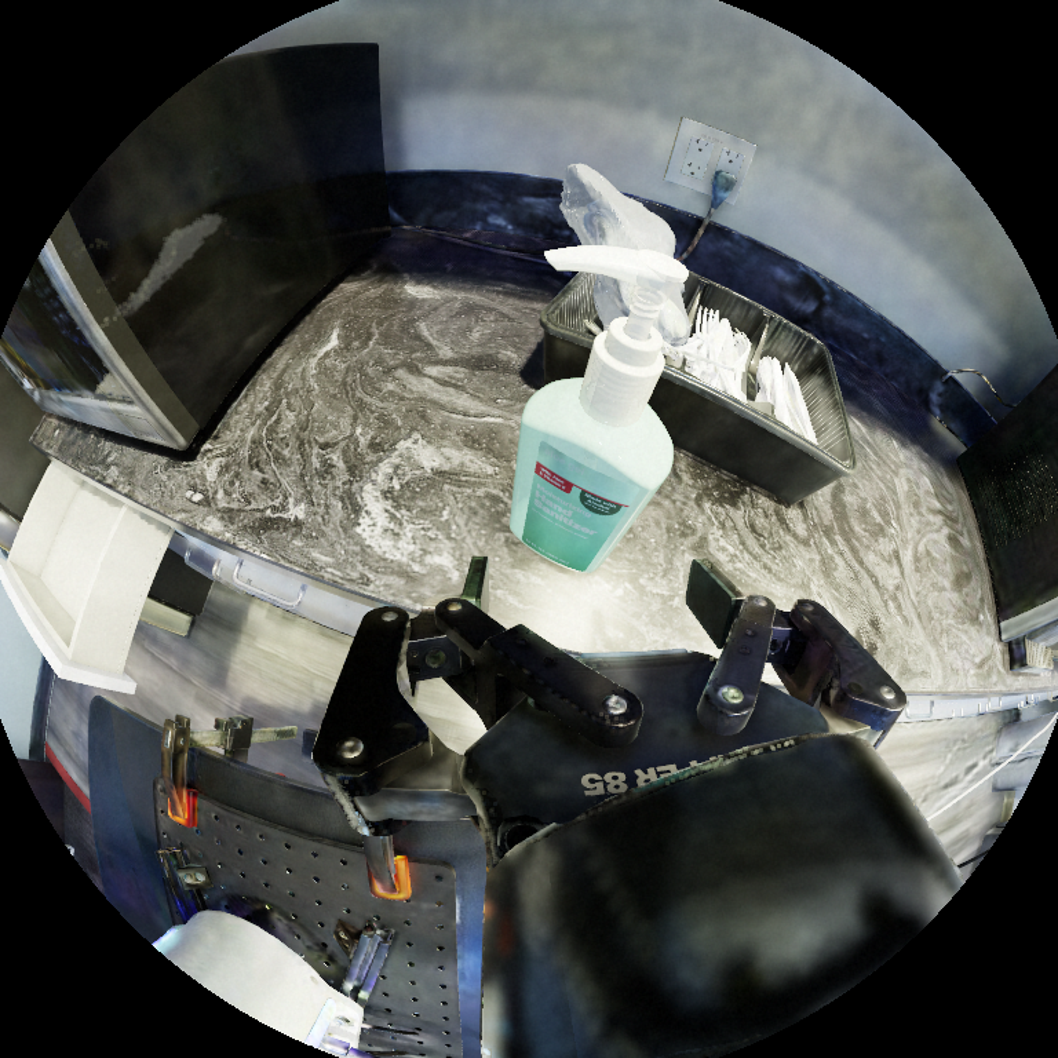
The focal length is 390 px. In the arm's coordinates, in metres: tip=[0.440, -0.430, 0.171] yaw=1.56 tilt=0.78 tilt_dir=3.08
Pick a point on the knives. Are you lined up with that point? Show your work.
Knives: at (794, 389)
Where the gripper would land, going straight down: (554, 614)
Error right in the image ~ 0.279 m
Error up in the image ~ 0.231 m
Image right, in the arm's axes = (cos(yaw), sin(yaw)) = (cos(1.56), sin(1.56)) = (0.011, 1.000)
Image up, in the arm's axes = (-sin(yaw), cos(yaw)) = (-1.000, 0.011)
Move = error right * image right + error up * image up = 0.279 * (0.011, 1.000) + 0.231 * (-1.000, 0.011) = (-0.228, 0.282) m
New position = tip + move = (0.440, -0.430) + (-0.228, 0.282) = (0.212, -0.148) m
Distance to move = sqrt((-0.228)**2 + 0.282**2) = 0.363 m
Lined up (within 0.02 m)? 0.363 >= 0.02, so no
